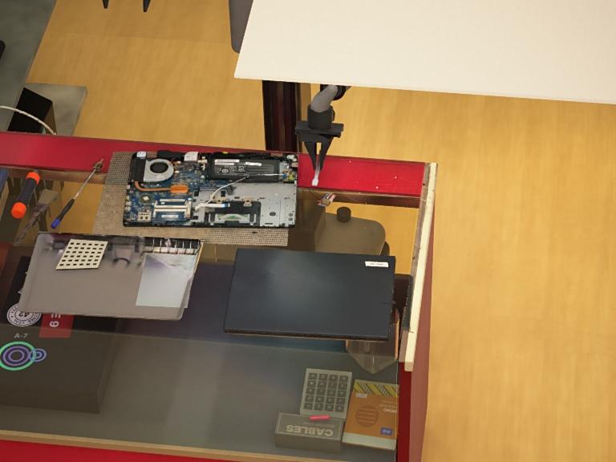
[INFO] dist the open laptop chassis near (162, 205) to the long screwdriver near (55, 224): 0.24 m.
[INFO] the open laptop chassis near (162, 205) depth: 4.25 m.
[INFO] camera-nearest of the laptop bottom cover near (103, 273) and pixel (58, 77): The laptop bottom cover near (103, 273).
[INFO] the long screwdriver near (55, 224) depth: 4.22 m.
[INFO] the black closed laptop near (277, 281) observed depth: 4.04 m.
[INFO] pixel (598, 446) distance from lens: 4.87 m.
[INFO] farther one between pixel (369, 97) and pixel (509, 348): Pixel (369, 97).
